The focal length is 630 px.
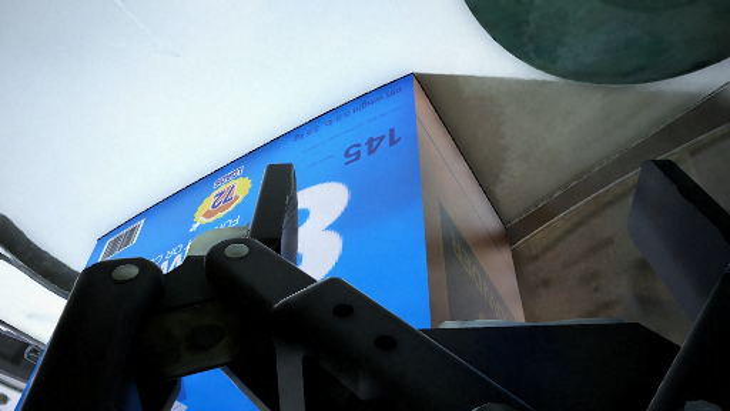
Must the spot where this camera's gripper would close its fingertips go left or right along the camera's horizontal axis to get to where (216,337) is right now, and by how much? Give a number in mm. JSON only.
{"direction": "left", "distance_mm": 52}

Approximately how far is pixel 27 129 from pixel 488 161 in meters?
0.323

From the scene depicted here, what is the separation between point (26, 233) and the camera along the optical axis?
0.502m

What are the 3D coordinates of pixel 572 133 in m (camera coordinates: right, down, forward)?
(0.145, -0.050, 0.443)

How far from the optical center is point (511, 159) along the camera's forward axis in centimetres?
45.8

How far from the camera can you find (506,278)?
0.433 meters

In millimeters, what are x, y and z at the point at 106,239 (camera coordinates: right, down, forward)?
(-203, 26, 495)

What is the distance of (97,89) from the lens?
41.6 centimetres

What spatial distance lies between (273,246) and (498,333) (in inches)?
1.84

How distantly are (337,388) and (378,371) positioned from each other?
24 millimetres

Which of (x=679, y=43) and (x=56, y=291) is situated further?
(x=56, y=291)

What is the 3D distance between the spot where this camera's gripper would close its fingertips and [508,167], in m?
0.303

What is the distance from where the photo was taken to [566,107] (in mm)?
429

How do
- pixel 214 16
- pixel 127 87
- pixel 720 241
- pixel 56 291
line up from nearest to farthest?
pixel 720 241
pixel 214 16
pixel 127 87
pixel 56 291

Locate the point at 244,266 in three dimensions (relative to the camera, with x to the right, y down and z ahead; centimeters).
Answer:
(-2.1, 1.0, 10.9)

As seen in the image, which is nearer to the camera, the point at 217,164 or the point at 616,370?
the point at 616,370

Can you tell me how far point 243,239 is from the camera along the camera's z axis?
117mm

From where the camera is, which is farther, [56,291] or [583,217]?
[56,291]

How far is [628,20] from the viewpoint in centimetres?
37.2

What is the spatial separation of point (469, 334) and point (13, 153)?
1.459 ft

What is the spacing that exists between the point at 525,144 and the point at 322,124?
14.5cm

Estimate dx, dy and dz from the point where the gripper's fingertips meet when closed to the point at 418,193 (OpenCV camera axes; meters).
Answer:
(0.002, 0.003, 0.149)

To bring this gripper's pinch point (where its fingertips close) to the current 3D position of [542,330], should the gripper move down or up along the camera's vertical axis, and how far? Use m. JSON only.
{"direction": "down", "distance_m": 0.029}

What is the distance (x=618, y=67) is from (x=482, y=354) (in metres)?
0.354

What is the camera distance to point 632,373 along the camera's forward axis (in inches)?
3.53

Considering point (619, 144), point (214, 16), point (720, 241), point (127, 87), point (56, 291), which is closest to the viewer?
point (720, 241)

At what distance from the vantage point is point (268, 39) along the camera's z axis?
0.393 metres
